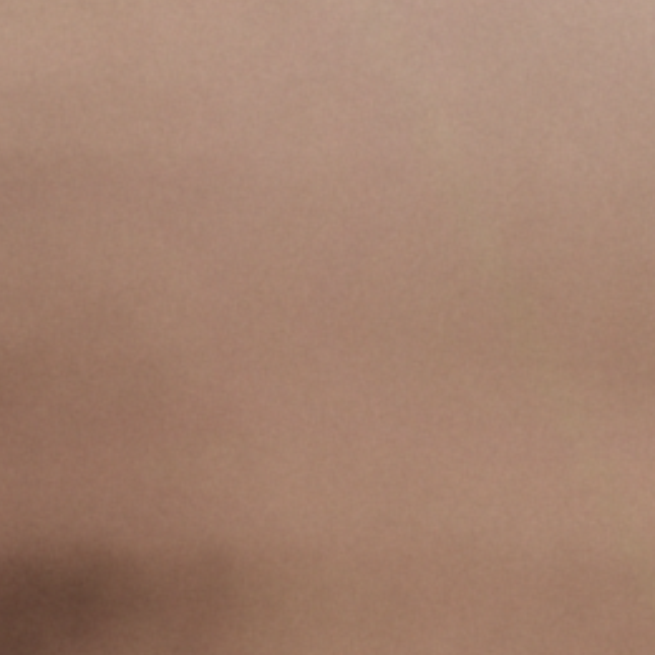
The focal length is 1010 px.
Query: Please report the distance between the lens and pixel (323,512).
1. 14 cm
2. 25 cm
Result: 2
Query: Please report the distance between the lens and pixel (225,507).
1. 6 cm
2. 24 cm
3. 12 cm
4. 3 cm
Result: 2
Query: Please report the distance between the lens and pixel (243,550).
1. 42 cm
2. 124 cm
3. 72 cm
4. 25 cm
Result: 4
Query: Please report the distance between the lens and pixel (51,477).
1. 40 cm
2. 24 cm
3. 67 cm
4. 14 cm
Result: 2
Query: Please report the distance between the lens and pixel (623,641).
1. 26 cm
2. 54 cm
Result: 1
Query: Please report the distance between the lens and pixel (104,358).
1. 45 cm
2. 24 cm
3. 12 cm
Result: 2
